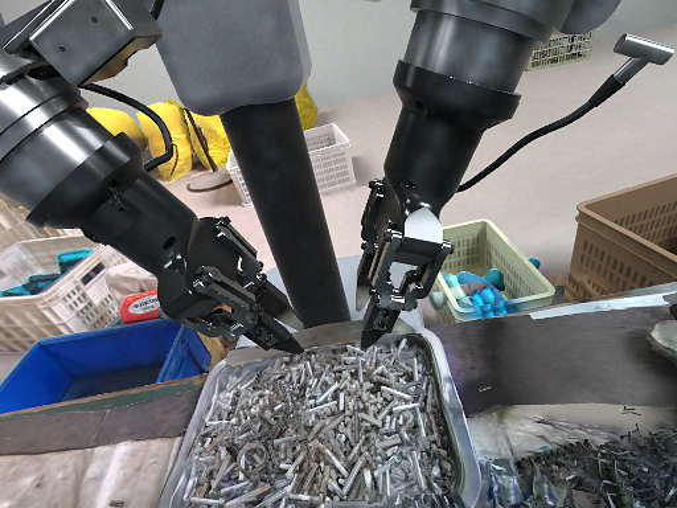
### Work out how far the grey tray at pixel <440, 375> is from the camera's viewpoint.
12.6in

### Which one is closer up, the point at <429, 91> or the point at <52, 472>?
The point at <429, 91>

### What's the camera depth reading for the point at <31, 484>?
13.7in

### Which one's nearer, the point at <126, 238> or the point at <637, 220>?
The point at <126, 238>

